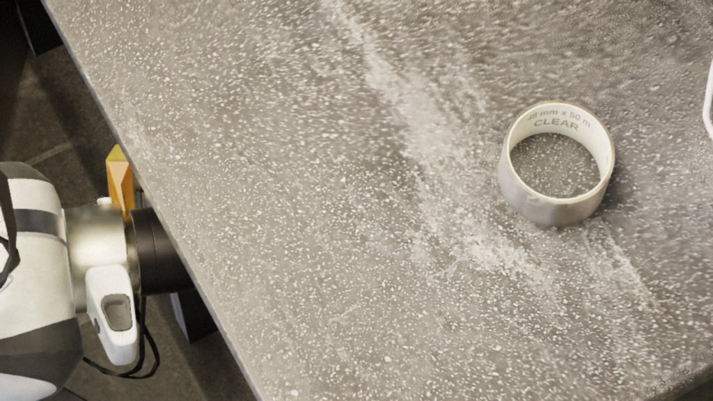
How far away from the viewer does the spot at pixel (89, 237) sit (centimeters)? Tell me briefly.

The spot at pixel (89, 237) sits about 137 centimeters away.

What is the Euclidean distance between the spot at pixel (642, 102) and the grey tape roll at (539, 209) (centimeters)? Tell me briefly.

It comes to 14 centimeters.

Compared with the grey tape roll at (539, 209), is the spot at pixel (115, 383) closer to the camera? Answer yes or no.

no

